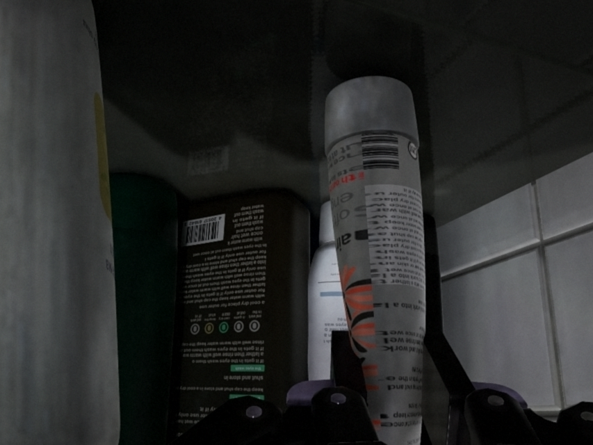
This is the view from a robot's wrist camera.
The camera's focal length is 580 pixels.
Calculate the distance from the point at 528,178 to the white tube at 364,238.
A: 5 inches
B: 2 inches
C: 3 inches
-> A
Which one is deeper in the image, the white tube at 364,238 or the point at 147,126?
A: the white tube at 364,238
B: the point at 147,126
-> B
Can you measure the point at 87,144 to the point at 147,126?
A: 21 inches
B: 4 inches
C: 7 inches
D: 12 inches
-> B
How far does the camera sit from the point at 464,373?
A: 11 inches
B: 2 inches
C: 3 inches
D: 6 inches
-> D
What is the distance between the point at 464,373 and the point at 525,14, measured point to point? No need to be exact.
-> 4 inches
